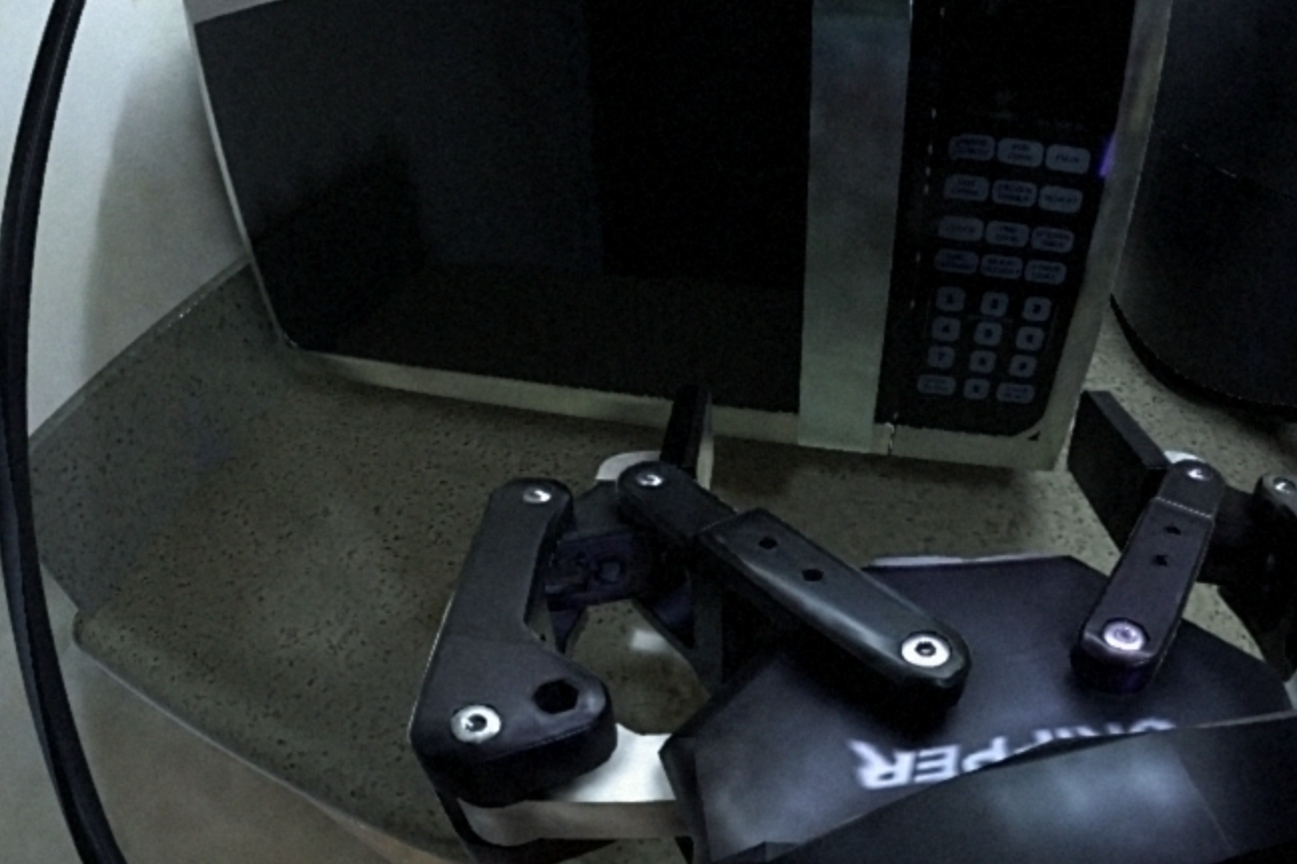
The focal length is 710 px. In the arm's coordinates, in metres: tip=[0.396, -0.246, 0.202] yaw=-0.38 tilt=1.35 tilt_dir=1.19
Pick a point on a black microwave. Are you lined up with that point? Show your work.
Black microwave: pixel (566, 243)
Where the gripper would land, going straight down: (837, 706)
Error right in the picture ≈ -0.121 m
Error up in the picture ≈ 0.144 m
Picture right, in the arm's axes = (cos(yaw), sin(yaw)) = (cos(-0.38), sin(-0.38)) = (0.929, -0.371)
Picture up, in the arm's axes = (-sin(yaw), cos(yaw)) = (0.371, 0.929)
Move = error right × picture right + error up × picture up = -0.121 × (0.929, -0.371) + 0.144 × (0.371, 0.929) = (-0.059, 0.179) m
Goal = tip + move = (0.396, -0.246) + (-0.059, 0.179) = (0.337, -0.067) m
Distance to move = √((-0.059)² + 0.179²) = 0.188 m
Lined up (within 0.02 m)? 0.188 ≥ 0.02, so no
